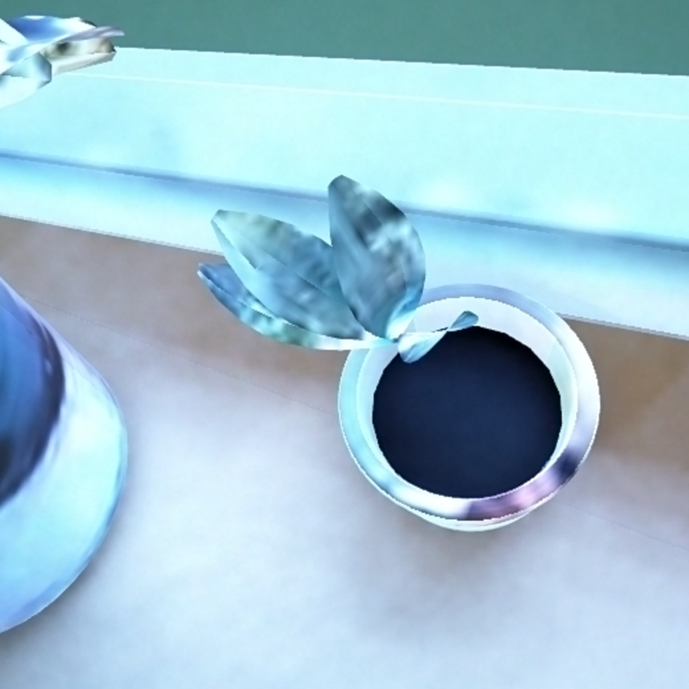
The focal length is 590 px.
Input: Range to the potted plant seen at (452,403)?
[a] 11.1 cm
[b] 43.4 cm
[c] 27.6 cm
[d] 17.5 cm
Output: [a] 11.1 cm
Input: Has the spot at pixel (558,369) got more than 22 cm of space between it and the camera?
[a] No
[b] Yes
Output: [a] No
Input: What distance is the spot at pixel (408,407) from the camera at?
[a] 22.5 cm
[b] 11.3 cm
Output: [b] 11.3 cm
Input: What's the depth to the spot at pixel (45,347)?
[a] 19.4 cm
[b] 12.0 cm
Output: [b] 12.0 cm
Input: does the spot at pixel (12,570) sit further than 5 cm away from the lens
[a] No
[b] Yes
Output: [b] Yes
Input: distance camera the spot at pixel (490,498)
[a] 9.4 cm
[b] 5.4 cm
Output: [a] 9.4 cm
